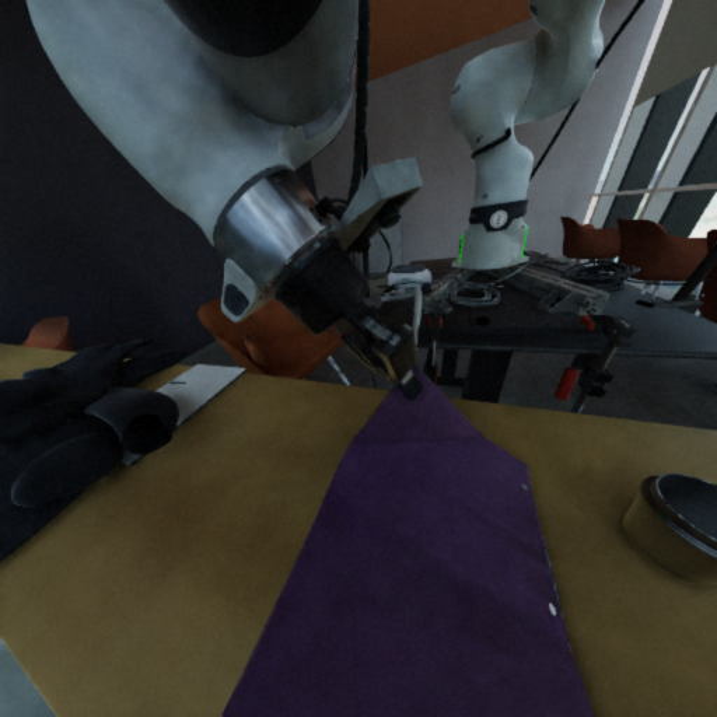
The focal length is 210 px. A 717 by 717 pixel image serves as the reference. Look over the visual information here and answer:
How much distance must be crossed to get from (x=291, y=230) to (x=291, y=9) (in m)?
0.081

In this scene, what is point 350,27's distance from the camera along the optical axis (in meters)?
0.111

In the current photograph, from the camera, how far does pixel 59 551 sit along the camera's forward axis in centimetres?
29.1

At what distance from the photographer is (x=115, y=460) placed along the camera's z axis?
0.372m

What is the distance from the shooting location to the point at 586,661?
0.566ft

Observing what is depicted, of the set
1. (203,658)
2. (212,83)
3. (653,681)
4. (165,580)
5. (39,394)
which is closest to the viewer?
(212,83)

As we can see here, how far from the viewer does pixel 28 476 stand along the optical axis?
337 millimetres

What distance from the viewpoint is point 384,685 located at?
12.2 centimetres

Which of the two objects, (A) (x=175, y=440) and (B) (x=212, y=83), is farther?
(A) (x=175, y=440)

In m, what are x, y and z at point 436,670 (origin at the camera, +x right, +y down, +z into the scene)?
(0.049, 0.195, 0.134)

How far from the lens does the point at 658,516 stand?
7.61 inches

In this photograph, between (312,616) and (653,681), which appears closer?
(312,616)

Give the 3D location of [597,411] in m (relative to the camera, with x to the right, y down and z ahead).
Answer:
(1.332, 0.293, 1.192)

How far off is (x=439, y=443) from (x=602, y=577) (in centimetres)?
18.5

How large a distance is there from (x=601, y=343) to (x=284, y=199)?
0.499m

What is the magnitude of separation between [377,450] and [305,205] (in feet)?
0.754

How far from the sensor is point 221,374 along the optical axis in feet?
2.008
